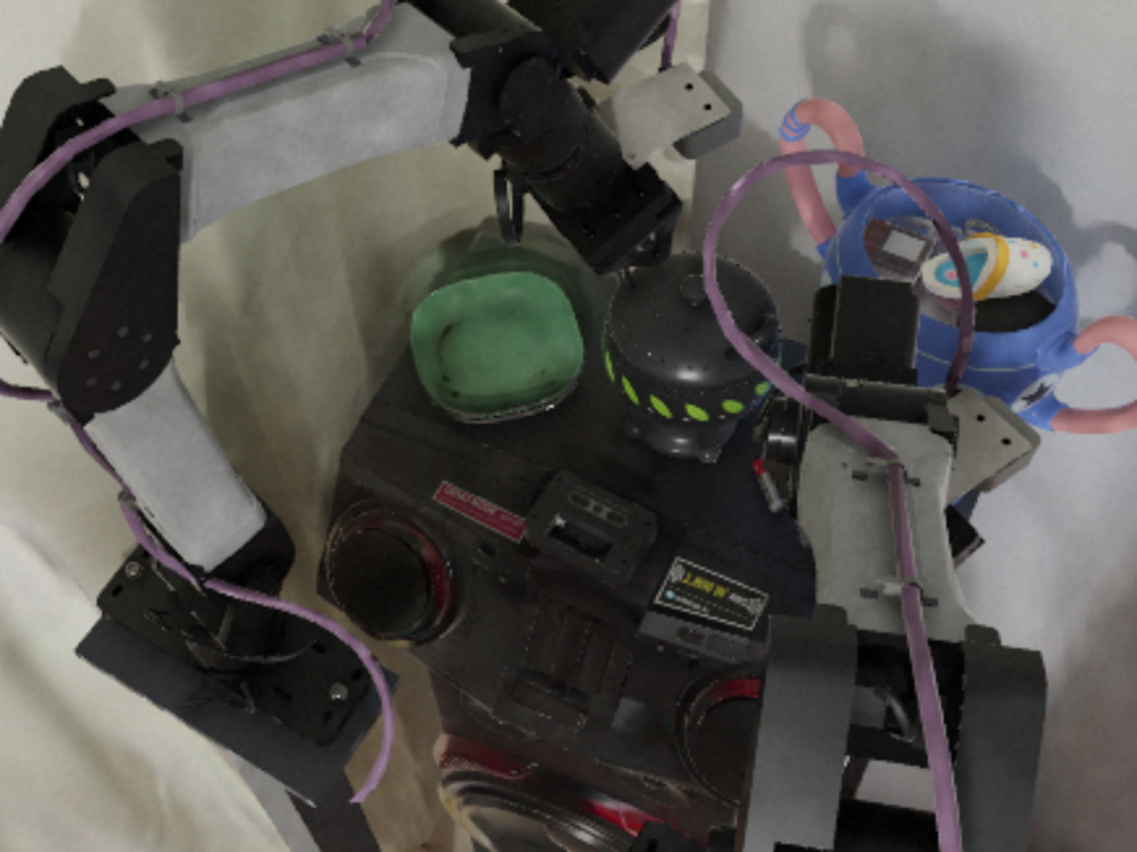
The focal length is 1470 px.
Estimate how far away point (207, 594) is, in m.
0.870
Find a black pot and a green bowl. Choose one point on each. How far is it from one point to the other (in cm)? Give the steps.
Black pot: pixel (707, 416), depth ≈ 105.0 cm
Green bowl: pixel (461, 367), depth ≈ 119.1 cm
Difference across the image ≈ 18.0 cm
Depth difference = 119.1 - 105.0 = 14.1 cm
Straight-line distance = √(difference across the image² + depth difference²) = √(18.0² + 14.1²) = 22.9 cm
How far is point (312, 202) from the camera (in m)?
1.089
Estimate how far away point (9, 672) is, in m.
1.251
